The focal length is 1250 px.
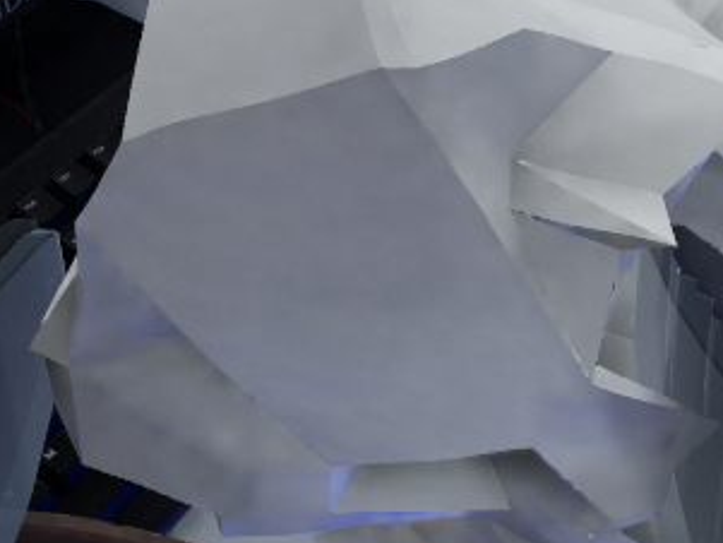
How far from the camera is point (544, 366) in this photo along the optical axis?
84 mm

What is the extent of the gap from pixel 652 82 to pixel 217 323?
0.033 meters

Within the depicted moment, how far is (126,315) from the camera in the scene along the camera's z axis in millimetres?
87

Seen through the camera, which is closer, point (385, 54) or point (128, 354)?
point (385, 54)

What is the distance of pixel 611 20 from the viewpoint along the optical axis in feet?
0.277

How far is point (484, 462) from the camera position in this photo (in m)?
0.106

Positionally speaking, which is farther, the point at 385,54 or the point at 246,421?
the point at 246,421

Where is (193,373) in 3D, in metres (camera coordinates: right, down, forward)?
(-0.012, 0.007, 0.093)

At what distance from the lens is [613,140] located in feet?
0.249

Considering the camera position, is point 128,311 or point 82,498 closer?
point 128,311

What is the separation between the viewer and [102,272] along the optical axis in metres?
0.083

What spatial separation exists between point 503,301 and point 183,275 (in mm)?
21

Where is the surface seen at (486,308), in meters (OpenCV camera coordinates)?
(0.008, 0.002, 0.080)

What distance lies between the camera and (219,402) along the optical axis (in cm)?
9.5

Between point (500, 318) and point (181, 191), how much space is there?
0.071 feet

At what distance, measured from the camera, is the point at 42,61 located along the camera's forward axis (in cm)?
60.6

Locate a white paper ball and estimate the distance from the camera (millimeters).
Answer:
(445, 339), 83 millimeters

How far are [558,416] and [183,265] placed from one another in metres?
0.028
